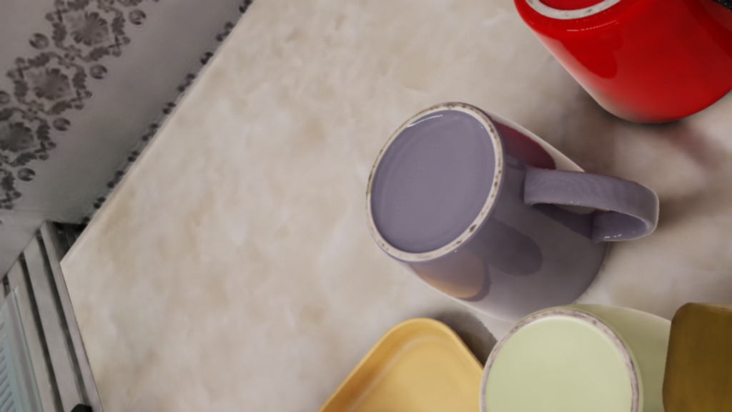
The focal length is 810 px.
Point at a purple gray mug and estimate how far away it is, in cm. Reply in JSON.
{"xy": [502, 240], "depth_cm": 33.0}
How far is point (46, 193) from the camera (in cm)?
74.9
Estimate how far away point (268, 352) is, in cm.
50.6
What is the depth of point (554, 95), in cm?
42.8
